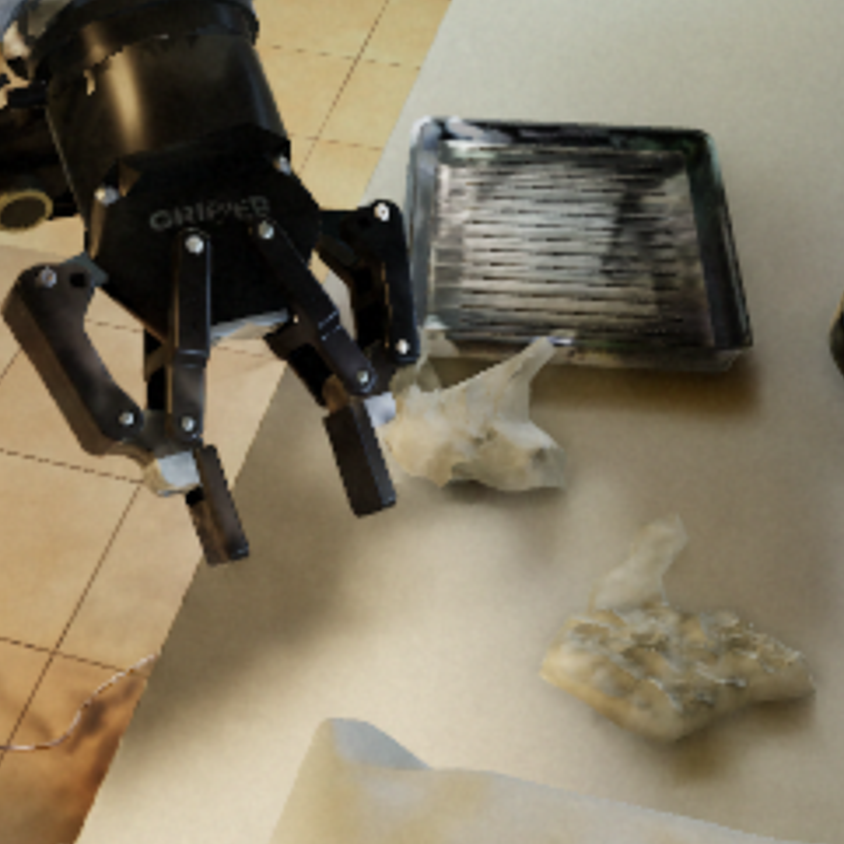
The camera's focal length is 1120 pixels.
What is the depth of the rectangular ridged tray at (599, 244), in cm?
89.2
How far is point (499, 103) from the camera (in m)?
1.059
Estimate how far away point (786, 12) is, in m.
1.154
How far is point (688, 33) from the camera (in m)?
1.132
